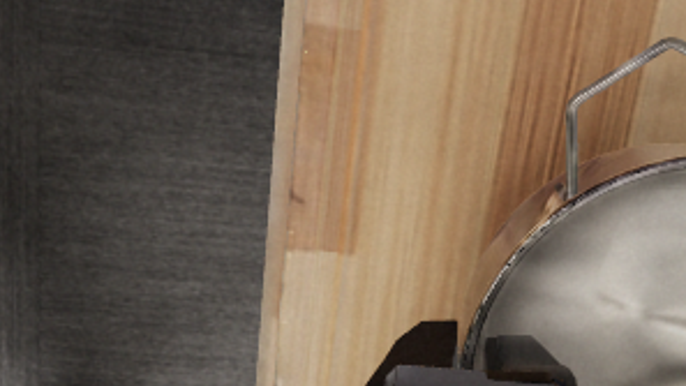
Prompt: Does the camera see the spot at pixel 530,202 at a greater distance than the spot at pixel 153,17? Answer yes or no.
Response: no

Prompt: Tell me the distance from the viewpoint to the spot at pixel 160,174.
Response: Around 78.0 centimetres.

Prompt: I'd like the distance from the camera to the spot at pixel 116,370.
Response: It's roughly 83.7 centimetres from the lens.

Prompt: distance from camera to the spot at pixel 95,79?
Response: 75.4 centimetres.

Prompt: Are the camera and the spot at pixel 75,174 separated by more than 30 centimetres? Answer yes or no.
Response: yes

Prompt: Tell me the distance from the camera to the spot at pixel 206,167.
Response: The camera is 77.9 centimetres from the spot at pixel 206,167.

